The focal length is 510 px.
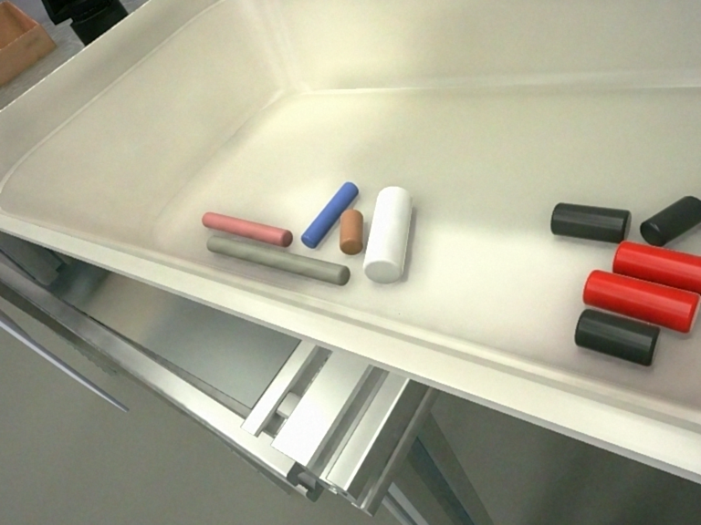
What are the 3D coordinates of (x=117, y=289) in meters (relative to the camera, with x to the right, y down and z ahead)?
(-0.143, 0.017, 0.314)

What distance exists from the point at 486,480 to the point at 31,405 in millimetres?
1298

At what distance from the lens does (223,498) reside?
104.2cm

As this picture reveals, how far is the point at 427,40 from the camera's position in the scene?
324 mm

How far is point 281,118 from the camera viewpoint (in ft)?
1.257

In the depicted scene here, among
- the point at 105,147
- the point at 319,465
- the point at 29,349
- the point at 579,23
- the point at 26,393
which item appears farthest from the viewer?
the point at 29,349

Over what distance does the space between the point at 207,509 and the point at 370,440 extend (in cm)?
99.9

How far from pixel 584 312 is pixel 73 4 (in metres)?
0.634

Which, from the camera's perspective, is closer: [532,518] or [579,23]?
[579,23]

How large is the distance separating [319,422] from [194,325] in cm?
9.9

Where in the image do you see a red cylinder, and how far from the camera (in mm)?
[685, 309], 164 mm

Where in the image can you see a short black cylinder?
(657, 236)

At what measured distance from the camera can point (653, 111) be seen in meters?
0.248

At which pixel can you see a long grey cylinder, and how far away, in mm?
(332, 274), 239 mm

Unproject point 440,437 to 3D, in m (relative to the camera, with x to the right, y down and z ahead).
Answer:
(0.047, 0.092, 0.270)

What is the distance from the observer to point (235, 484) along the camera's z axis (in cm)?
105.3

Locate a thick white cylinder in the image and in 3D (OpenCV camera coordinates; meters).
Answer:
(390, 238), at (0.018, -0.011, 0.230)

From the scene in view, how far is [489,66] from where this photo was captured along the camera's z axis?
12.04 inches

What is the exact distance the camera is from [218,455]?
111.7 centimetres

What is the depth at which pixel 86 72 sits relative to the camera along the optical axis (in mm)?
341

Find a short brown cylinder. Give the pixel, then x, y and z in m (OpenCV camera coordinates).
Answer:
(349, 243), at (-0.001, -0.009, 0.248)

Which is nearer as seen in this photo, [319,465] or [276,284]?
[319,465]
